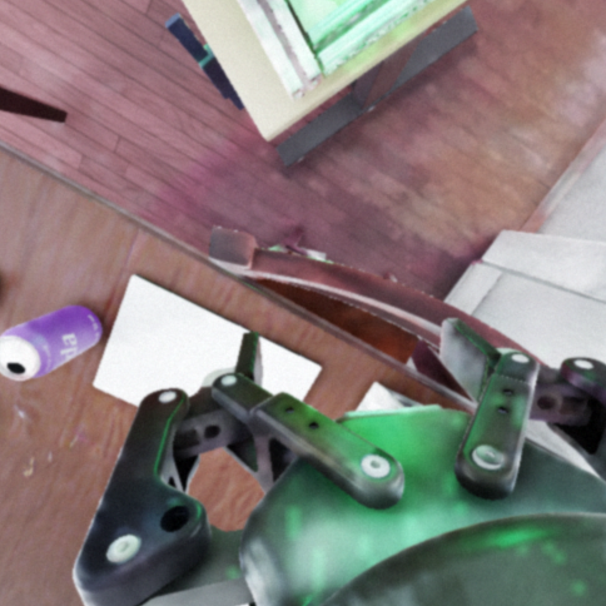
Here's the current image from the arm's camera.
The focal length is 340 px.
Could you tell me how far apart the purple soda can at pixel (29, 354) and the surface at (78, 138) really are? 107 cm
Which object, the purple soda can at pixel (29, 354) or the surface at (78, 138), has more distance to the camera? the surface at (78, 138)
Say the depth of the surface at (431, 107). 109 cm
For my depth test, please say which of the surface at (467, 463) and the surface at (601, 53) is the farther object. the surface at (601, 53)
